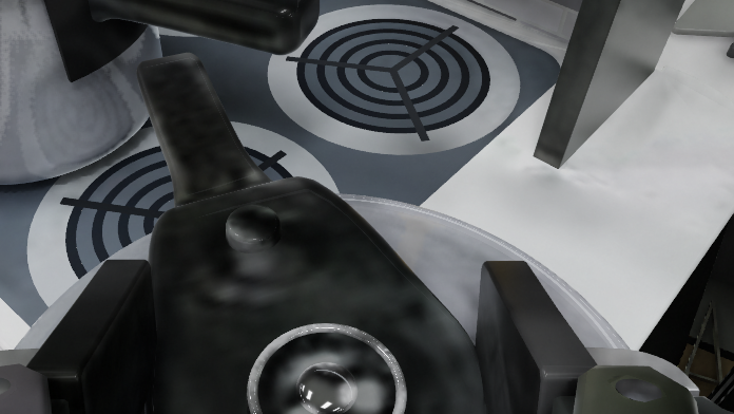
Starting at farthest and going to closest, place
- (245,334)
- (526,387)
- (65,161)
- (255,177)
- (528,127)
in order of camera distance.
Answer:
(528,127) → (65,161) → (255,177) → (245,334) → (526,387)

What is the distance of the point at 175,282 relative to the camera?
0.421 feet

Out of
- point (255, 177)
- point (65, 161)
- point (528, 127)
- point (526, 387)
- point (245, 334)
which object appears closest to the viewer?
point (526, 387)

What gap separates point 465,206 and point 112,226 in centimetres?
13.6

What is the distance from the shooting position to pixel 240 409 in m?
0.109

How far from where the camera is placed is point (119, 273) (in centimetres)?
10.6

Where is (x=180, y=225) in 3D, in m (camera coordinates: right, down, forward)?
(-0.038, 0.004, 0.141)

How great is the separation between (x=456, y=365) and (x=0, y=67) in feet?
0.612

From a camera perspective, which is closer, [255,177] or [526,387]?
[526,387]

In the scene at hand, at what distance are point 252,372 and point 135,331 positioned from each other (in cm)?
2.0

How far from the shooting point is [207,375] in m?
0.113

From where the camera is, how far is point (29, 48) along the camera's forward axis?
225 mm

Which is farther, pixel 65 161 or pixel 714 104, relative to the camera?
pixel 714 104

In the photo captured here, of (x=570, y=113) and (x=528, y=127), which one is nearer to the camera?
(x=570, y=113)

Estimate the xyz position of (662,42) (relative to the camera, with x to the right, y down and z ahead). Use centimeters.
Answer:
(13.2, -7.3, 32.6)

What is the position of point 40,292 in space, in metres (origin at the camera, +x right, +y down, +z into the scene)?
(-0.114, 0.029, 0.235)

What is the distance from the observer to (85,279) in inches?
5.68

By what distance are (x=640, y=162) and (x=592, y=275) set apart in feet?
0.227

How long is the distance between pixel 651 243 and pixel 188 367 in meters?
0.204

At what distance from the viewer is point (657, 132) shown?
312mm

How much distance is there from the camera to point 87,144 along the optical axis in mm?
262

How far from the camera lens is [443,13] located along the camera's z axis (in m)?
0.372

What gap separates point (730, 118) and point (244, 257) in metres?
0.267
